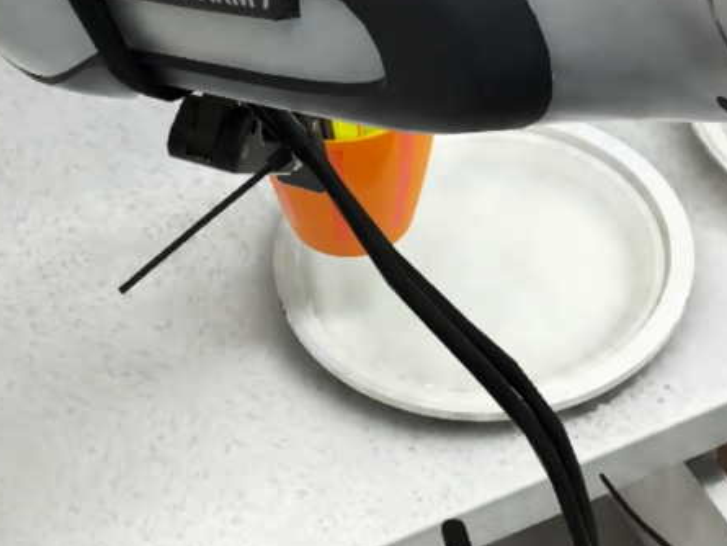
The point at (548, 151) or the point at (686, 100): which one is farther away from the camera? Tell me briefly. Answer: It's the point at (548, 151).
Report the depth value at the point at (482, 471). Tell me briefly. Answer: Its depth is about 104.4 cm.
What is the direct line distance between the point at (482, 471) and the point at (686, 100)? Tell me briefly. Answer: I'd say 52.4 cm.
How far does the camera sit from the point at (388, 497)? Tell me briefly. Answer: I'd say 103.7 cm.
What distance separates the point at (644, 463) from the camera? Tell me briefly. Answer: It's about 106.6 cm away.
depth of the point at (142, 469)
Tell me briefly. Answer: 105.3 cm, roughly.
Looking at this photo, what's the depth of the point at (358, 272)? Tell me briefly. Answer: I'd say 111.8 cm.
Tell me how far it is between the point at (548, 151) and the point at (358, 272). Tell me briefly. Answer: About 10.3 cm apart.
